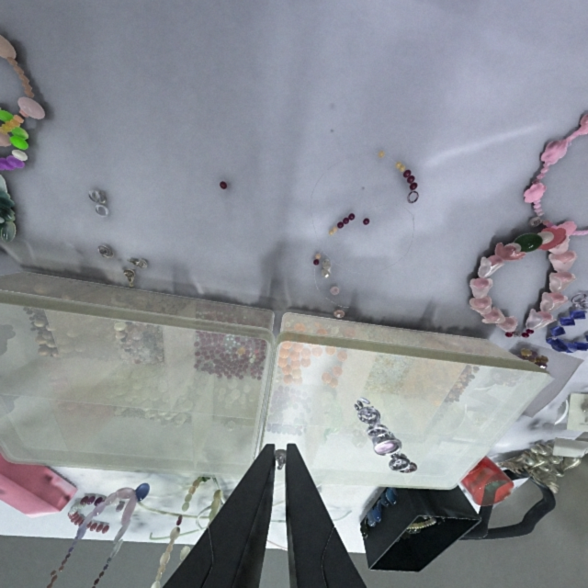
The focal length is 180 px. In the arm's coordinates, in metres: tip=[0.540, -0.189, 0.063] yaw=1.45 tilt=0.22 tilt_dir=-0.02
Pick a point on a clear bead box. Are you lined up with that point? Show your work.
Clear bead box: pixel (118, 401)
Going straight down, the gripper lands at: (284, 383)
Gap right in the image ≈ -0.101 m
Gap up in the image ≈ -0.009 m
Image right, in the arm's axes = (cos(yaw), sin(yaw)) = (cos(1.45), sin(1.45)) = (0.121, 0.993)
Image up, in the arm's axes = (-sin(yaw), cos(yaw)) = (-0.993, 0.121)
Move = gap right × image right + gap up × image up = -0.101 × (0.121, 0.993) + (-0.009) × (-0.993, 0.121) = (-0.003, -0.101) m
Goal = tip + move = (0.540, -0.189) + (-0.003, -0.101) = (0.537, -0.290) m
Length of the move = √((-0.003)² + (-0.101)²) = 0.101 m
Lined up (within 0.02 m)? 0.101 ≥ 0.02, so no
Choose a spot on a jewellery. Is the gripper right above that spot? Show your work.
Jewellery: pixel (389, 441)
Going straight down, the gripper lands at: (284, 383)
Gap right in the image ≈ 0.069 m
Gap up in the image ≈ -0.042 m
Image right, in the arm's axes = (cos(yaw), sin(yaw)) = (cos(1.45), sin(1.45)) = (0.121, 0.993)
Image up, in the arm's axes = (-sin(yaw), cos(yaw)) = (-0.993, 0.121)
Move = gap right × image right + gap up × image up = 0.069 × (0.121, 0.993) + (-0.042) × (-0.993, 0.121) = (0.050, 0.063) m
Goal = tip + move = (0.540, -0.189) + (0.050, 0.063) = (0.590, -0.126) m
Length of the move = √(0.050² + 0.063²) = 0.080 m
Lined up (within 0.02 m)? 0.080 ≥ 0.02, so no
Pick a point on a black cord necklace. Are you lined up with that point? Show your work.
Black cord necklace: pixel (545, 478)
Going straight down, the gripper lands at: (284, 383)
Gap right in the image ≈ 0.292 m
Gap up in the image ≈ -0.180 m
Image right, in the arm's axes = (cos(yaw), sin(yaw)) = (cos(1.45), sin(1.45)) = (0.121, 0.993)
Image up, in the arm's axes = (-sin(yaw), cos(yaw)) = (-0.993, 0.121)
Move = gap right × image right + gap up × image up = 0.292 × (0.121, 0.993) + (-0.180) × (-0.993, 0.121) = (0.214, 0.268) m
Goal = tip + move = (0.540, -0.189) + (0.214, 0.268) = (0.754, 0.079) m
Length of the move = √(0.214² + 0.268²) = 0.343 m
Lined up (within 0.02 m)? 0.343 ≥ 0.02, so no
